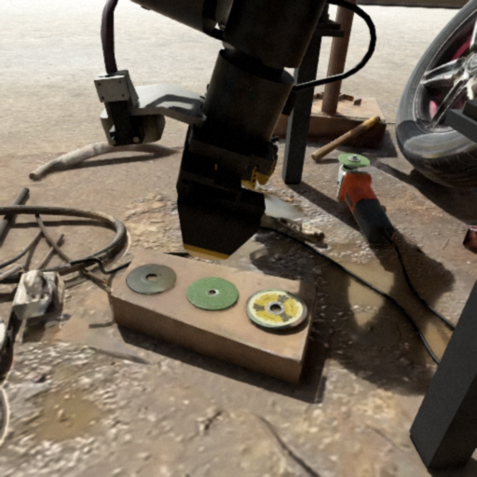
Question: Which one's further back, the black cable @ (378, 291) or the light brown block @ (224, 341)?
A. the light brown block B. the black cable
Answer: B. the black cable

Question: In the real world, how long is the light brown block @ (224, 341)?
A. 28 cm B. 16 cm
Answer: A. 28 cm

